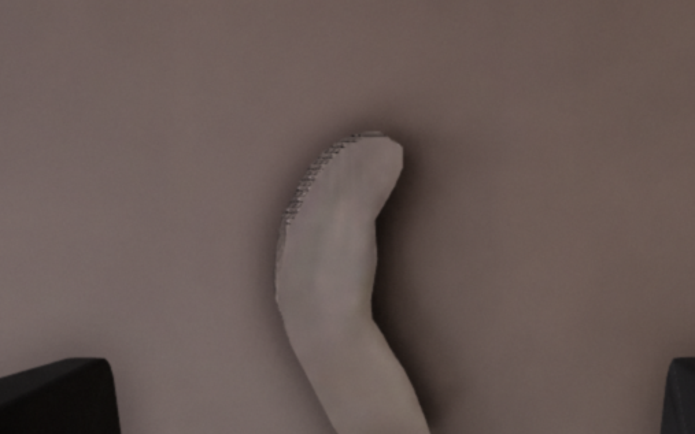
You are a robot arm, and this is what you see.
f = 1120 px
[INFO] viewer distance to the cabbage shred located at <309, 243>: 9 cm
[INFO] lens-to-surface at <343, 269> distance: 9 cm
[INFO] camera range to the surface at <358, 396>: 10 cm
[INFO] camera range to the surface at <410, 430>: 10 cm
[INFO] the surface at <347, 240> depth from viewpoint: 9 cm
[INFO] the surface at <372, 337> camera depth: 10 cm
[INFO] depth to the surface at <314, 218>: 9 cm
